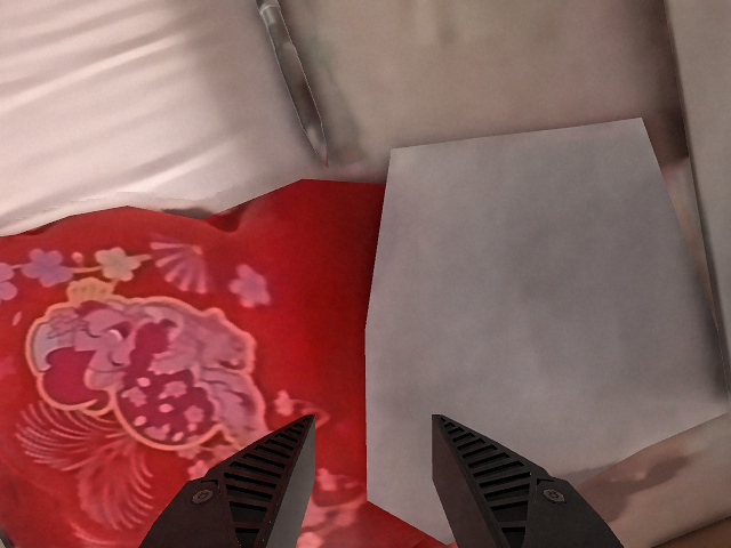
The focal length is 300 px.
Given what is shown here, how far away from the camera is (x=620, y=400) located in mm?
182

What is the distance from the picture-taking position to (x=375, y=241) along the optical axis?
6.49 inches

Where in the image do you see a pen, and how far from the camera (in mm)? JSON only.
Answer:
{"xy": [296, 86], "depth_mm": 149}

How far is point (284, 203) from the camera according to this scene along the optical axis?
0.524 ft

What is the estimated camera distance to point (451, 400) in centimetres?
16.4

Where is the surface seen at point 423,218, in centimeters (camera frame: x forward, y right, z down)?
(15.7, 3.0, -2.9)

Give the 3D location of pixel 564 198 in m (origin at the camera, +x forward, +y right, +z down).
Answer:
(0.169, 0.112, -0.043)

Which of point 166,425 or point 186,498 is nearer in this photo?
point 186,498

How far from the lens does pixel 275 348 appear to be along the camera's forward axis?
0.537 feet

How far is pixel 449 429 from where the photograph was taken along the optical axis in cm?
11.4

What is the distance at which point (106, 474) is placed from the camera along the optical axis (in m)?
0.16

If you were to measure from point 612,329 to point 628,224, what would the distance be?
0.06 m

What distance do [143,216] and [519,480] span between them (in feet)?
0.64

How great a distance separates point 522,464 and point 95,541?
0.745 ft

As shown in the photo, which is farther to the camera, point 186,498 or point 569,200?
point 569,200

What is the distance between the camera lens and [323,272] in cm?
16.3
